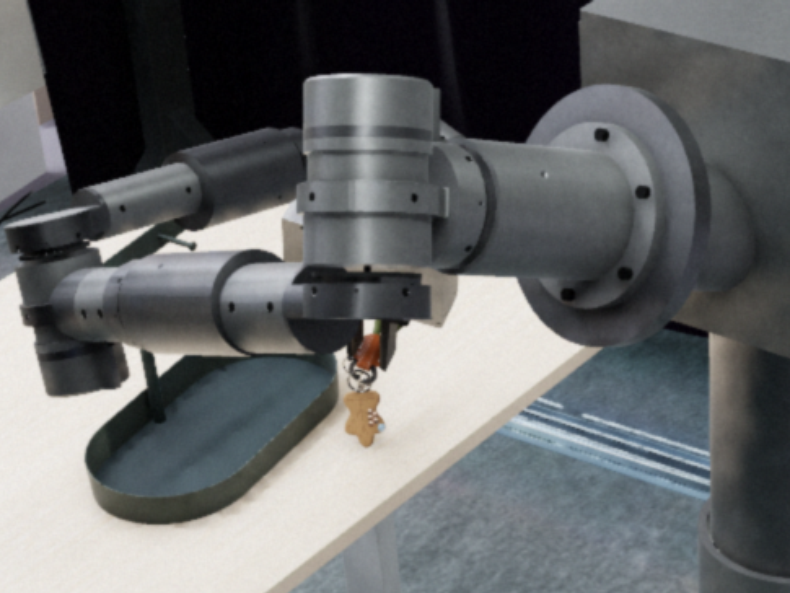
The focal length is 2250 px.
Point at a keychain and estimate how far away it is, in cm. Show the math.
Pixel: (360, 426)
Edges: (361, 344), (365, 447)
Apparent span = √((365 - 361)² + (447 - 344)²) = 103 px
Physical span ≈ 9.7 cm
Distance from the camera = focal length · physical span / apparent span = 2250 · 9.7 / 103 = 211.9 cm
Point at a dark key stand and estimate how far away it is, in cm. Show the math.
Pixel: (222, 411)
Edges: (93, 435), (301, 440)
Apparent span = √((301 - 93)² + (440 - 435)²) = 208 px
Physical span ≈ 19.1 cm
Distance from the camera = focal length · physical span / apparent span = 2250 · 19.1 / 208 = 206.6 cm
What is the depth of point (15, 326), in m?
2.30
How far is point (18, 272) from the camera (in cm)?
154.7
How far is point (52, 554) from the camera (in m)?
1.97
